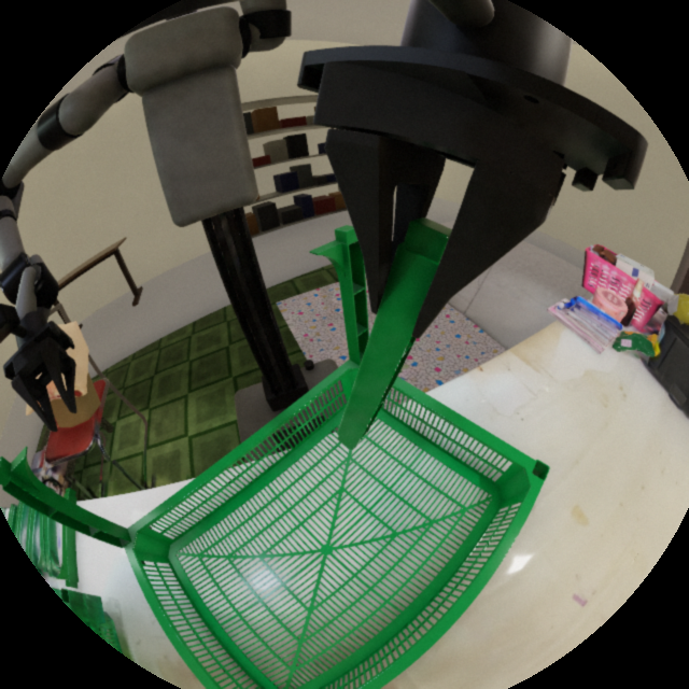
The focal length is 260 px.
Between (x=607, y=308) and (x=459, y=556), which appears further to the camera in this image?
(x=607, y=308)

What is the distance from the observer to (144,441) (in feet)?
3.454

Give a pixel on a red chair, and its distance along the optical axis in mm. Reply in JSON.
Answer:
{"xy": [66, 437], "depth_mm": 580}

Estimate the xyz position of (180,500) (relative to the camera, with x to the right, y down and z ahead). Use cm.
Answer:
(-16.6, 15.8, 19.7)

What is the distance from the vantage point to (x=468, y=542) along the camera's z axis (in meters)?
0.188

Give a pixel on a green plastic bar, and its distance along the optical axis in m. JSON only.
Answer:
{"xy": [116, 534], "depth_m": 0.139}

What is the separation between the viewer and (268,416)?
931 millimetres

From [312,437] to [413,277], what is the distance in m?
0.258

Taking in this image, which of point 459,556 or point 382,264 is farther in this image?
point 459,556

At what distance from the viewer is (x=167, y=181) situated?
1.021 ft

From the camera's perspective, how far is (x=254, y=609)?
15.1 cm

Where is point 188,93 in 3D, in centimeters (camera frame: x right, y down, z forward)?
(-25.0, -40.4, 22.7)

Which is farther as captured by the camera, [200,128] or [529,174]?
[200,128]

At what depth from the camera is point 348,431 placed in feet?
0.597

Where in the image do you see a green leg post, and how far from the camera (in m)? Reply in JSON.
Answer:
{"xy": [418, 249], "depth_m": 0.090}

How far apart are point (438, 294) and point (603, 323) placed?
0.538 meters

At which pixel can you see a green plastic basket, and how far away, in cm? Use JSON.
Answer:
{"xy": [503, 490], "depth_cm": 21.5}

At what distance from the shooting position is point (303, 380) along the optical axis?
3.064ft

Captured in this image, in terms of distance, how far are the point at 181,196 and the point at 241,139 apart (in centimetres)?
14.1

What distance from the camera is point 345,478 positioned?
261mm

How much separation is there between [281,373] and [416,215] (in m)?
0.804
